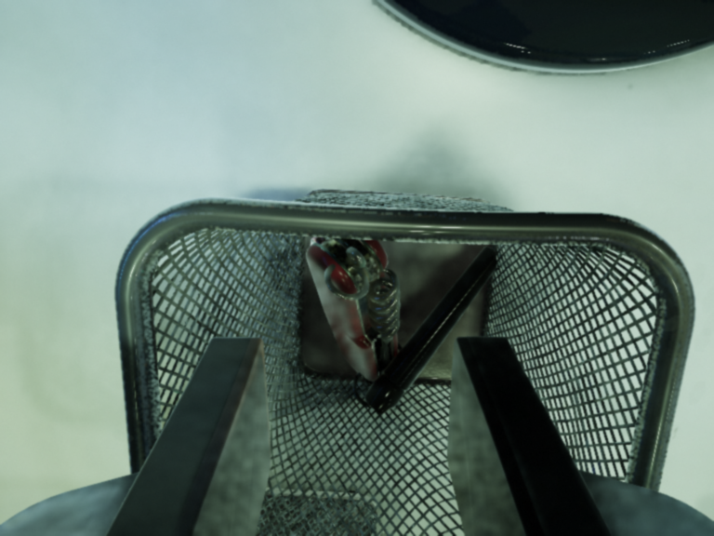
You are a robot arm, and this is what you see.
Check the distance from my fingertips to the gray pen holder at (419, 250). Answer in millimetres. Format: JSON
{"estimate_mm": 25}

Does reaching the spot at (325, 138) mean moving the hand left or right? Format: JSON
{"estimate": "left"}

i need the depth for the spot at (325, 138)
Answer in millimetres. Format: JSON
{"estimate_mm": 197}

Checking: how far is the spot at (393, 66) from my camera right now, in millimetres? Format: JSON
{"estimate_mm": 189}

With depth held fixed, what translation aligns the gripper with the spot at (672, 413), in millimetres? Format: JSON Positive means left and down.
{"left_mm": -54, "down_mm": 12}

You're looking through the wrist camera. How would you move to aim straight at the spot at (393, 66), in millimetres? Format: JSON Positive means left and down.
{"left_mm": -12, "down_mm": -42}

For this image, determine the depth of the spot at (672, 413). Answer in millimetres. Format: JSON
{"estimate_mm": 97}

